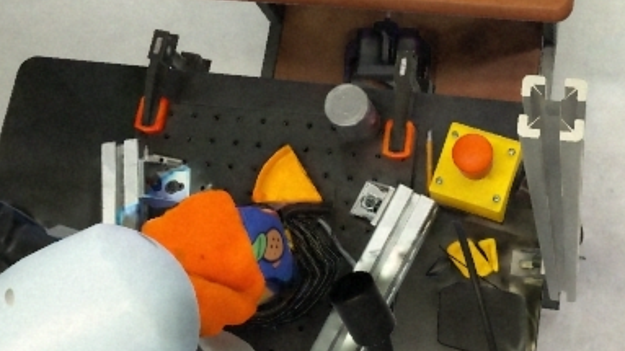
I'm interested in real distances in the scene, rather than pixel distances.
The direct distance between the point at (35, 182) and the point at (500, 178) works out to 50 centimetres.
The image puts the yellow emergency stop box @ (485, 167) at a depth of 84 centimetres.
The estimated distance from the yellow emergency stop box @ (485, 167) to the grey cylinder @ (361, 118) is 14 centimetres.
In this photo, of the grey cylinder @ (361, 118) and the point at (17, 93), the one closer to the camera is the grey cylinder @ (361, 118).
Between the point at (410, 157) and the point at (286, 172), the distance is 13 centimetres.
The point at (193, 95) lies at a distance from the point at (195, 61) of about 6 centimetres.
